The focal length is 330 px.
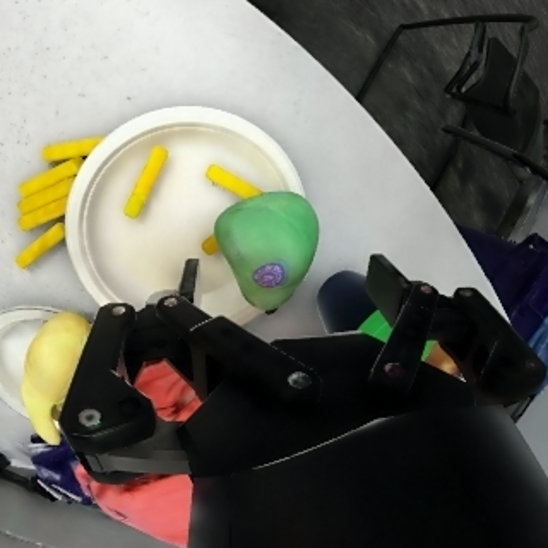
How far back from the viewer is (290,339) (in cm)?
10.4

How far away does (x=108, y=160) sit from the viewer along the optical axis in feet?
0.60

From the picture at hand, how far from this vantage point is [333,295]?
0.886 ft

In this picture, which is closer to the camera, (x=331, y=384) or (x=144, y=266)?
(x=331, y=384)

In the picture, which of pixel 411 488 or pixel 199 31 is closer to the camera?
pixel 411 488

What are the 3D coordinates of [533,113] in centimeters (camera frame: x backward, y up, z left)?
(-89.2, 54.1, -105.3)

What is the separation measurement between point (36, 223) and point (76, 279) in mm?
57

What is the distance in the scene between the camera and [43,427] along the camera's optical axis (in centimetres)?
19.9

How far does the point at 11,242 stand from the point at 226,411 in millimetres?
230

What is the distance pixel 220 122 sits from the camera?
19.4 centimetres

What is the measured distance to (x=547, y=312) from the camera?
29.68 inches

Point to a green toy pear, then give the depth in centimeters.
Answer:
(281, 237), 18.7 centimeters

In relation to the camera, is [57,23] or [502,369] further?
[57,23]

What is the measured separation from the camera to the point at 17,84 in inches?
5.78

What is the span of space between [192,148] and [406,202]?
20.5 centimetres

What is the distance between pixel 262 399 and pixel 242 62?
214mm

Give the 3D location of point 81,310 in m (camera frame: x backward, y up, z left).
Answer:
(-0.237, -0.036, 0.157)

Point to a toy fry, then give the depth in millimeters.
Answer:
(245, 189), 224 millimeters

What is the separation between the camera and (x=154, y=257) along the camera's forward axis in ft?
0.77

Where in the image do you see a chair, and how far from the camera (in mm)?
(497, 91), 789 mm
